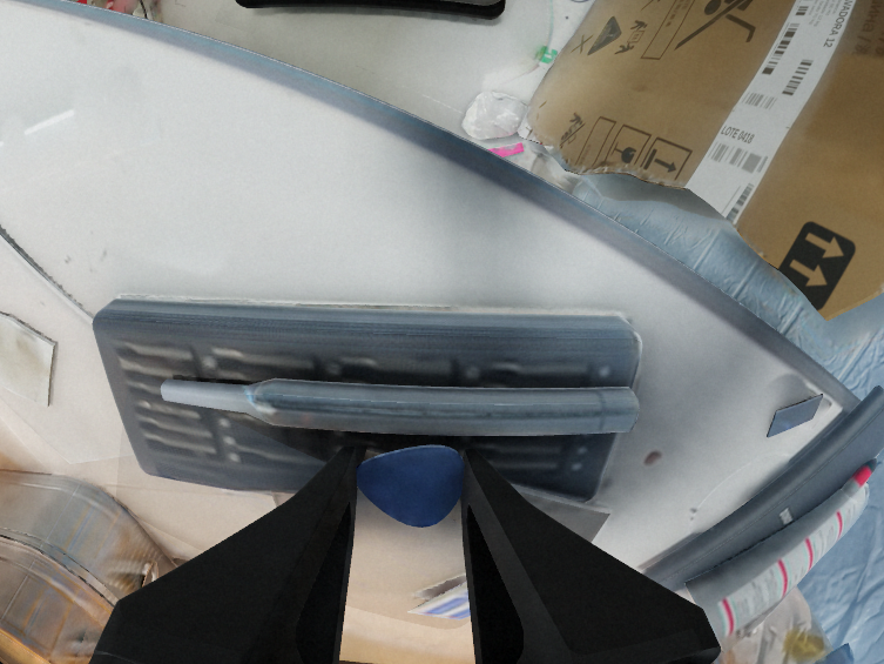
Which is nearest the camera out of the greyish container at column 58, row 508 and the grey rectangular slab at column 319, row 354? Reply in plain English. I'd say the grey rectangular slab.
How wide does the grey screwdriver at column 269, row 394 measure, in millimetres? Reply in plain English. 12 mm or so.
Please tell me the depth of the blue triangular pick at column 418, row 490 as seen from the camera. Give it in millimetres. Reply in plain English. 110 mm from the camera.
